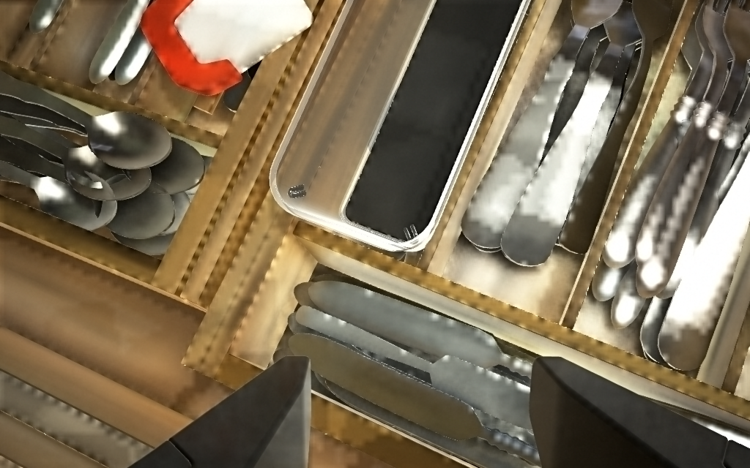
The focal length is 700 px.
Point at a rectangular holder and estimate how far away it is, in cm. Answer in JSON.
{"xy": [374, 184], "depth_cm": 34.8}
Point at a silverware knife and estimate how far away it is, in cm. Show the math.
Location: (444, 413)
Edges: (407, 419), (424, 383)
Span in pixels = √((424 − 407)² + (419 − 383)²) = 40 px
Real span ≈ 1.9 cm
Depth = focal length × real span / span in pixels = 700 × 1.9 / 40 = 33.2 cm
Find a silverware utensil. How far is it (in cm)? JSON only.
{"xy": [562, 168], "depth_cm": 34.2}
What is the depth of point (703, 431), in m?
0.08
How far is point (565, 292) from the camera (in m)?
0.35
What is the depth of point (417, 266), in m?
0.31
